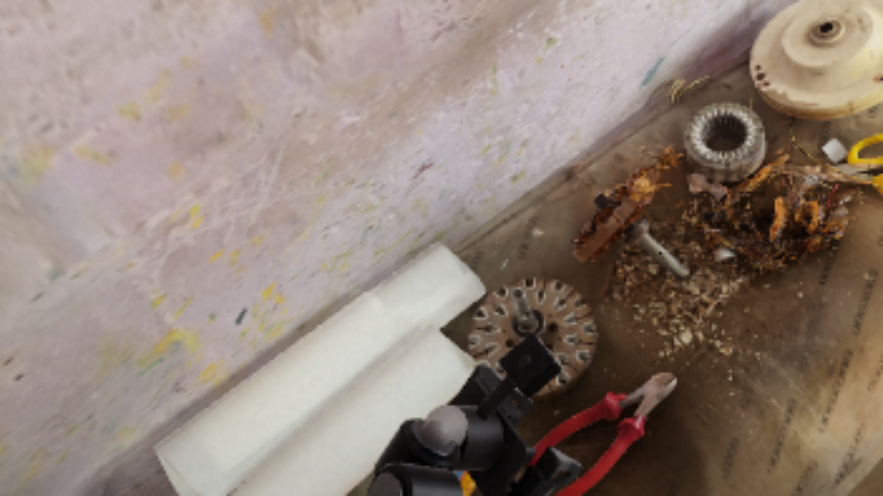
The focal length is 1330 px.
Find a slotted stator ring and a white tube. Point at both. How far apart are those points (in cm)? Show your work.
Slotted stator ring: pixel (745, 164), depth ≈ 153.1 cm
White tube: pixel (345, 356), depth ≈ 138.0 cm
Gap in the image plane ≈ 46.6 cm
Depth gap = 153.1 − 138.0 = 15.1 cm
Total distance = √(gap in the image plane² + depth gap²) = √(46.6² + 15.1²) = 49.0 cm
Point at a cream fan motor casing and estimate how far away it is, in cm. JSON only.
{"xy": [866, 51], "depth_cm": 153.3}
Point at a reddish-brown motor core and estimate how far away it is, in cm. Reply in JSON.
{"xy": [625, 220], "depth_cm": 141.8}
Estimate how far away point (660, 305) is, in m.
1.468
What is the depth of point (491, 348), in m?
1.415
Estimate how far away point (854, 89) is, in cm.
151.8
